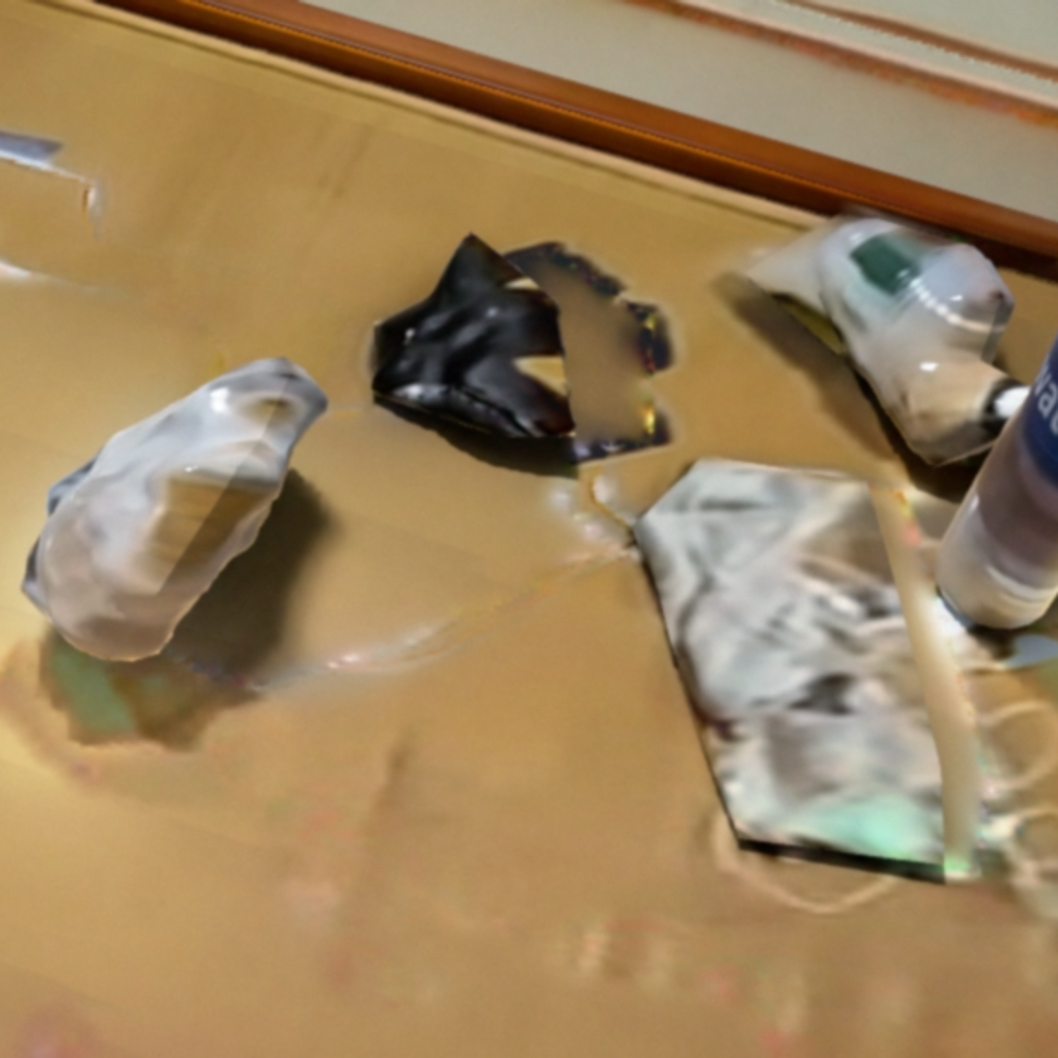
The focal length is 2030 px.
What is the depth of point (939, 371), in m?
1.234
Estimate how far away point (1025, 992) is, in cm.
108.6
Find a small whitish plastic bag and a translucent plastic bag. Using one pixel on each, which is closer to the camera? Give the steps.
Small whitish plastic bag: at (180, 478), depth ≈ 105.7 cm
Translucent plastic bag: at (956, 403), depth ≈ 121.5 cm
Depths: 105.7 < 121.5
Answer: small whitish plastic bag
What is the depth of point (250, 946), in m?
1.064
